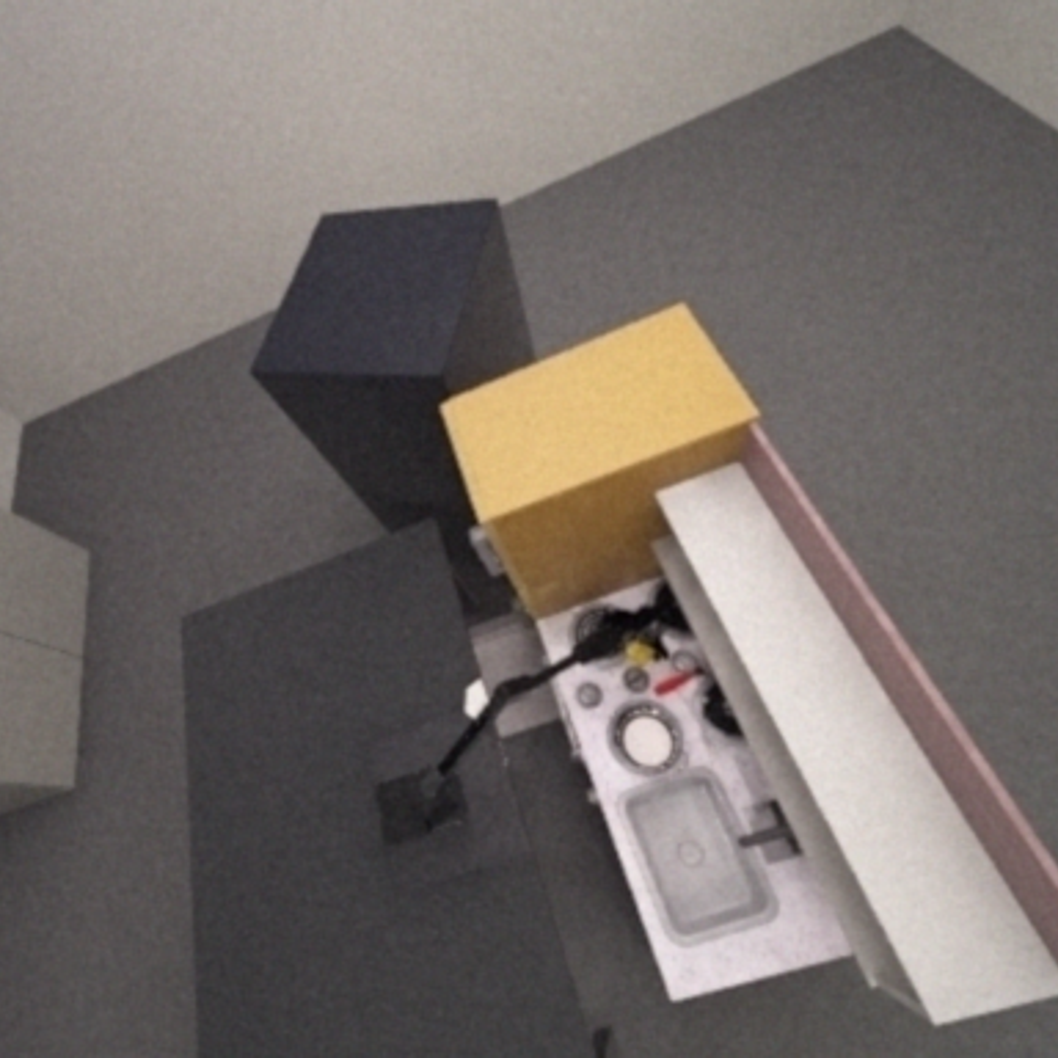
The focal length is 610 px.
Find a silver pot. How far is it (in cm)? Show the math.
Location: (651, 734)
Opposite edges: (654, 710), (654, 768)
Apparent span = 768 - 710 = 58 px
Real span ≈ 10.0 cm
Depth = focal length × real span / apparent span = 610 × 10.0 / 58 = 105.2 cm
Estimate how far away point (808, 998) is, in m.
1.280
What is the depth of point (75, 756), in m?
2.010
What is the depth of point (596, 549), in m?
1.050
